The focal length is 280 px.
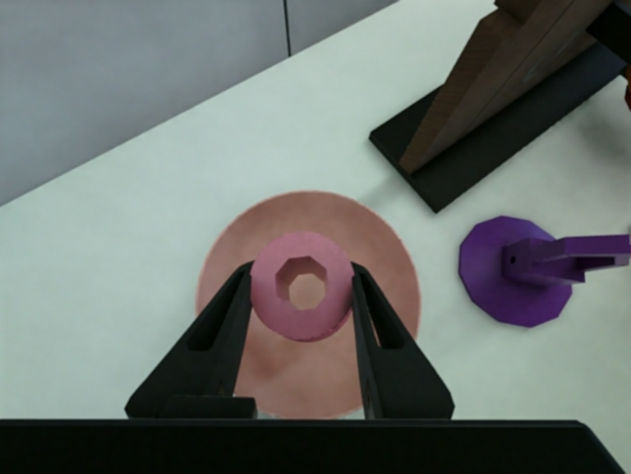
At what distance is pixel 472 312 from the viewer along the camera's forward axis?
9.72 inches

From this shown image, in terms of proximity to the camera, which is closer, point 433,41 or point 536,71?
point 536,71

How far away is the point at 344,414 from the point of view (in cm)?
16.0

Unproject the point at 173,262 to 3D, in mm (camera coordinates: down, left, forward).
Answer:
(23, 131, 257)

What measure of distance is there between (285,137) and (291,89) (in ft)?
0.204

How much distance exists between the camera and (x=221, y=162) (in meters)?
0.284

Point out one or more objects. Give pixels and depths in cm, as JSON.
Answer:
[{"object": "cover", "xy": [527, 271], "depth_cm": 21.0}]

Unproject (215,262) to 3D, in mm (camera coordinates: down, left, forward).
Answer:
(18, 70, 195)

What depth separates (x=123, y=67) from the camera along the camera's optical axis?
23.8cm

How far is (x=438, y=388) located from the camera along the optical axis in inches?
2.58

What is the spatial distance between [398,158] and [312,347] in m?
0.194

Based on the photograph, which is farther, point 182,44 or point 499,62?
point 182,44

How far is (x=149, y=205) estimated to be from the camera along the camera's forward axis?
27.2cm

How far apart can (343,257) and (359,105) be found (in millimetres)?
244

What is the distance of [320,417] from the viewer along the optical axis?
6.31 inches

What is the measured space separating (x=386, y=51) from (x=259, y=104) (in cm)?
16.2

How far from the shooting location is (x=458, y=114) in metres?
0.199

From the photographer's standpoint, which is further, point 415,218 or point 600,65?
point 600,65
